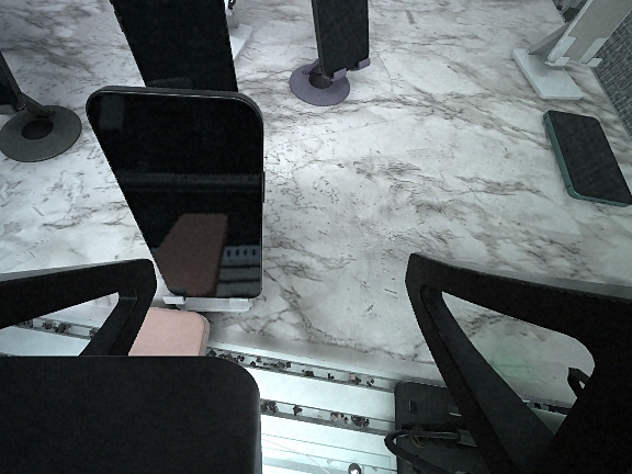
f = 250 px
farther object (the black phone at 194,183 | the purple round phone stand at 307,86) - The purple round phone stand
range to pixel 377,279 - 26 cm
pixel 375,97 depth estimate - 37 cm
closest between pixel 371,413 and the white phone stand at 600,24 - Pixel 371,413
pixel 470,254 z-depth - 29 cm
